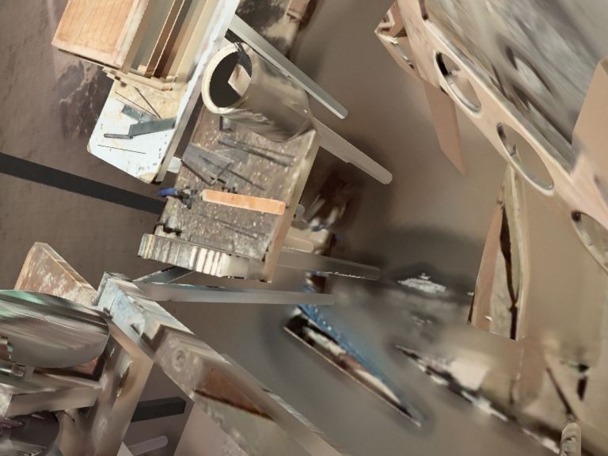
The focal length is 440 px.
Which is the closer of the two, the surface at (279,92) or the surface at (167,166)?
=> Looking at the surface at (279,92) and the surface at (167,166), what sits nearer the lens is the surface at (279,92).
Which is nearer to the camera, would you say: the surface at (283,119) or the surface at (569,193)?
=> Between the surface at (283,119) and the surface at (569,193), the one closer to the camera is the surface at (569,193).
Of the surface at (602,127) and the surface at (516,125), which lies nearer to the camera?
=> Looking at the surface at (602,127) and the surface at (516,125), what sits nearer the lens is the surface at (602,127).
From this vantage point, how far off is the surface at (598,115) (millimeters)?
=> The range from the camera to the surface at (598,115) is 374 mm.
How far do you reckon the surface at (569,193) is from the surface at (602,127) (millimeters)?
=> The straight-line distance between the surface at (569,193) and the surface at (602,127) is 180 mm.
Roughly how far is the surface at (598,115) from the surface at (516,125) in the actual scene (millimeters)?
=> The distance from the surface at (598,115) to the surface at (516,125) is 188 mm.
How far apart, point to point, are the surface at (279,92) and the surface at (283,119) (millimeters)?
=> The Euclidean distance from the surface at (279,92) to the surface at (283,119) measures 46 mm.
